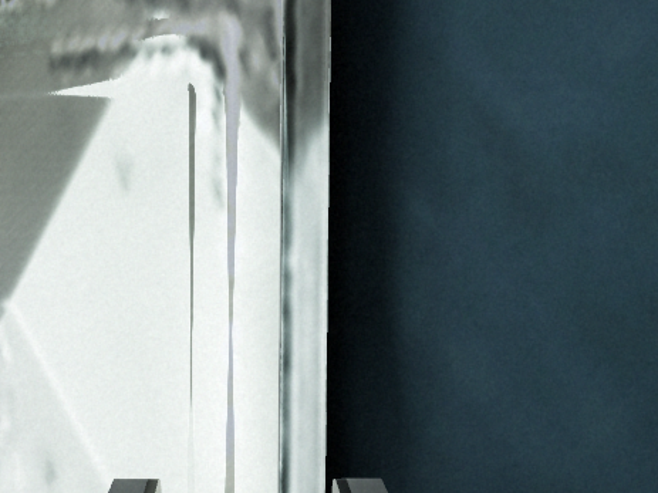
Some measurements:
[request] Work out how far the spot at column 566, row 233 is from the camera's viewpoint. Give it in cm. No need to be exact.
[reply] The camera is 16 cm from the spot at column 566, row 233.
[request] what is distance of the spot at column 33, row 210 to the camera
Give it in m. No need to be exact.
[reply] Approximately 0.25 m.
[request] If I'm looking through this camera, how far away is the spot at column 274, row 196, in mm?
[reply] The depth is 197 mm.
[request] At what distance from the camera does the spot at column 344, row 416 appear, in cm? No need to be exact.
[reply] Roughly 19 cm from the viewpoint.
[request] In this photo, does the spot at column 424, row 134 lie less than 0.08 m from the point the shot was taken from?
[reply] no
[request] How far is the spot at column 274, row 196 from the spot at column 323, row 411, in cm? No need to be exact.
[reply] Close to 4 cm.
